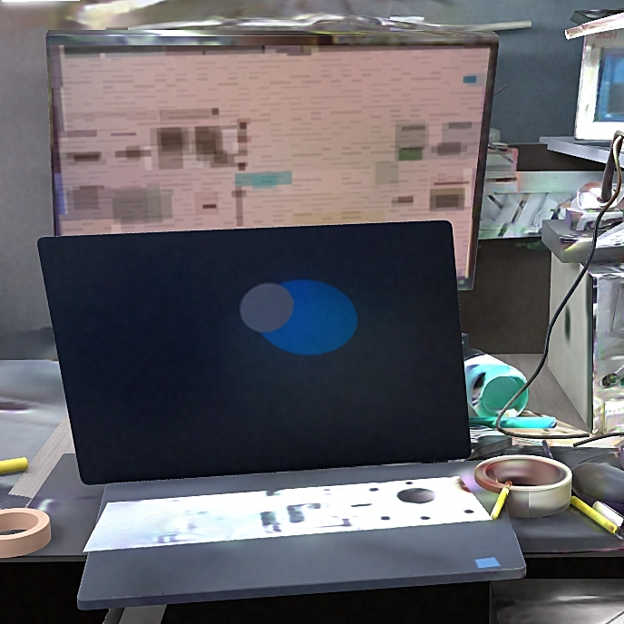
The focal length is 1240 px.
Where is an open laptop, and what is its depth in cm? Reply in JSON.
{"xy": [143, 381], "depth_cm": 124.6}
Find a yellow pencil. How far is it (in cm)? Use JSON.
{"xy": [9, 468], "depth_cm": 132.2}
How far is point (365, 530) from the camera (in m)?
1.116
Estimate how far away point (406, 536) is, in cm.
110.2
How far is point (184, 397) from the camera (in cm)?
125.1
